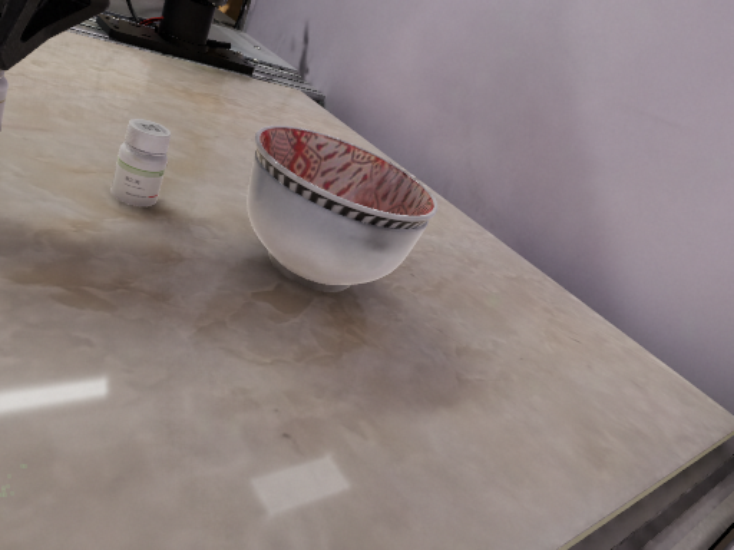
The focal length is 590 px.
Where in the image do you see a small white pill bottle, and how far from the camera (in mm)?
[131,165], 363 mm

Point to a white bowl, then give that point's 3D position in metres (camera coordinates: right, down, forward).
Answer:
(314, 244), at (-0.030, -0.017, 0.331)

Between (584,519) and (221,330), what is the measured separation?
203mm

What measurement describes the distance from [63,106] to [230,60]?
376mm

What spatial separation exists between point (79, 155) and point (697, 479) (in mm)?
481

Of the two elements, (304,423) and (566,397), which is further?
(566,397)

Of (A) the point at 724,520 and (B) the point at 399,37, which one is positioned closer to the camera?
(A) the point at 724,520

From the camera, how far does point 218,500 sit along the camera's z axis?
0.703 ft

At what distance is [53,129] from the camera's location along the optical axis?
427mm

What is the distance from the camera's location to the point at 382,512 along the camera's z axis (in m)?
0.240

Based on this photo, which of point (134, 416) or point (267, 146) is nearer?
point (134, 416)

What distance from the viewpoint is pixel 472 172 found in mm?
725

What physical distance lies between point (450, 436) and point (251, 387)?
10.5cm

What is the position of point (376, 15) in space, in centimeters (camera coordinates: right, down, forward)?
(1.3, -37.3, 84.0)

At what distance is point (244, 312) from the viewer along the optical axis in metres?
0.323

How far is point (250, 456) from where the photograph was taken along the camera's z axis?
0.781 feet

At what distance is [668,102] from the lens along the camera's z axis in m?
0.558

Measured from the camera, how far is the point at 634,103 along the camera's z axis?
58.2 centimetres

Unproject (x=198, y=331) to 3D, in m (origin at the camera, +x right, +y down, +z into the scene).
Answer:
(-0.084, 0.028, 0.293)
